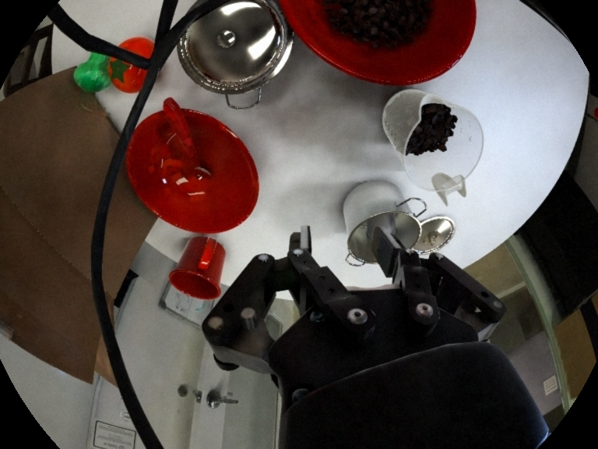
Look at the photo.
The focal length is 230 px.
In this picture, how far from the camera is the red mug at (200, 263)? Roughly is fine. 12 inches
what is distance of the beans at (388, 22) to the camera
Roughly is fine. 5 inches
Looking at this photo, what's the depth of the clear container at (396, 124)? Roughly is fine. 7 inches
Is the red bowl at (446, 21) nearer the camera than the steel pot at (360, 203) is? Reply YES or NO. YES
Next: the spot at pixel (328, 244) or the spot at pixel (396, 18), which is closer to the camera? the spot at pixel (396, 18)
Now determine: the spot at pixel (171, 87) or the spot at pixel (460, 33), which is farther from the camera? the spot at pixel (171, 87)
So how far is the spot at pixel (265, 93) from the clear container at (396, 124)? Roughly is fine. 5 inches
